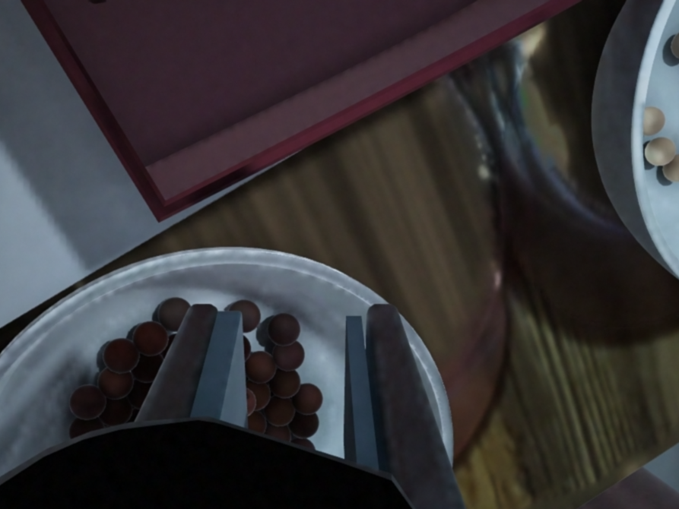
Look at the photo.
1. What's the range from the camera to the dark bead at pixel <287, 327>?
Options: 38mm | 82mm | 178mm | 385mm
178mm
2. What's the range from the camera to the point at <646, 9>?
Options: 16mm | 162mm | 34mm | 75mm
162mm
3. What's the range from the camera to the point at <660, 44>?
Options: 203mm | 438mm
203mm
4. What's the range from the camera to the point at <25, 302>?
Options: 344mm | 698mm | 1415mm | 169mm
169mm
5. Move the jaws to point at the point at <660, 44>: how far each way?
Options: 101mm right and 26mm up | 101mm right and 26mm down | 101mm left and 26mm down | 101mm left and 26mm up
101mm right and 26mm up
